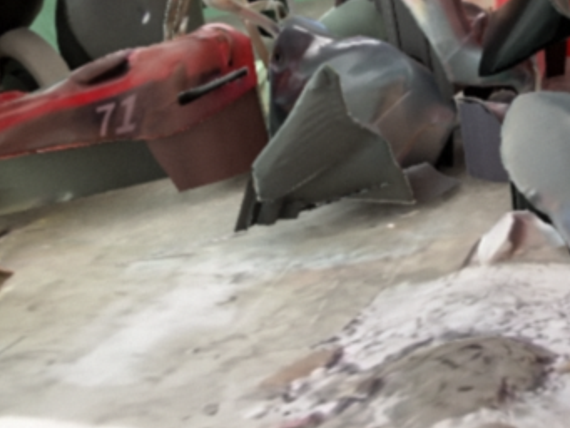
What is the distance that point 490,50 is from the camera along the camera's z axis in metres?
1.034

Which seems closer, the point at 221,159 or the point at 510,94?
the point at 510,94

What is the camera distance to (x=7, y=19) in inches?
73.78

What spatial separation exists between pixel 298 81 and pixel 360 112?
107mm

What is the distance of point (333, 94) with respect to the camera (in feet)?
3.288

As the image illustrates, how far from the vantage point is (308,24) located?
1234mm

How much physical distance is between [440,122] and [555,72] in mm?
481

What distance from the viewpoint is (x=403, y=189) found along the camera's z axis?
106.7 centimetres

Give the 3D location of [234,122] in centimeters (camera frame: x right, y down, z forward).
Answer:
(-9.3, -17.4, 144.2)

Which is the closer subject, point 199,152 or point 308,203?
point 308,203

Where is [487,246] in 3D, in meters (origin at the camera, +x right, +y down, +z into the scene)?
(0.237, 0.038, 0.837)

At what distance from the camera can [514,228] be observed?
33.20 inches

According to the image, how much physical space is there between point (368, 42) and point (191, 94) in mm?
318

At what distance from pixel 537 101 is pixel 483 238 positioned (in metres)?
0.189

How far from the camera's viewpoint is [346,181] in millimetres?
1119

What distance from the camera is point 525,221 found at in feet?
2.784

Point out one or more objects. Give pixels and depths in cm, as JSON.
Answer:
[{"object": "grey pointed panel", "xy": [291, 181], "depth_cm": 111.9}]

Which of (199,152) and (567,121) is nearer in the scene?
(567,121)
